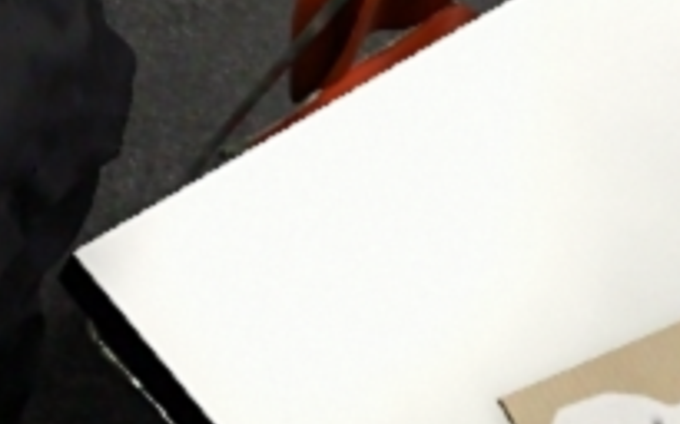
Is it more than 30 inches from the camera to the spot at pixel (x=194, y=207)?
No.
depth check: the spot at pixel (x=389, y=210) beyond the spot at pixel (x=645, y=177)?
No.
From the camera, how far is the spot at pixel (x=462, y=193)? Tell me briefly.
Roughly 21.3 inches from the viewpoint.
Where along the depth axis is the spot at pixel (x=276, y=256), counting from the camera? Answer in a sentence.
I'd estimate 17.7 inches.
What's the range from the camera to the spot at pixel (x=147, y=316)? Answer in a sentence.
I'd estimate 15.6 inches.
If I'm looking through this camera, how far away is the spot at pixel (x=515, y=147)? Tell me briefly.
Around 23.0 inches.
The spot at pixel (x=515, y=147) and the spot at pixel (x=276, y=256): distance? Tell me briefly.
Just about 7.7 inches.
